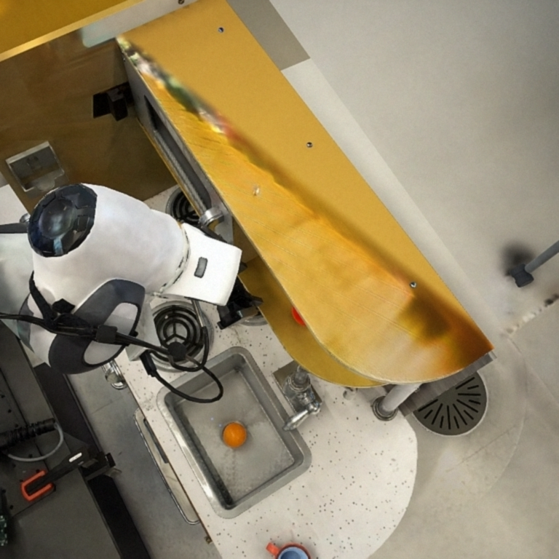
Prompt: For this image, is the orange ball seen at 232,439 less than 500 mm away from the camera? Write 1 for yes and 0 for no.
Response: 0

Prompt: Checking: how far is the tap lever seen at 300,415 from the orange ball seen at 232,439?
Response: 139 mm

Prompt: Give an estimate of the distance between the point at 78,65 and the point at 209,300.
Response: 444 mm

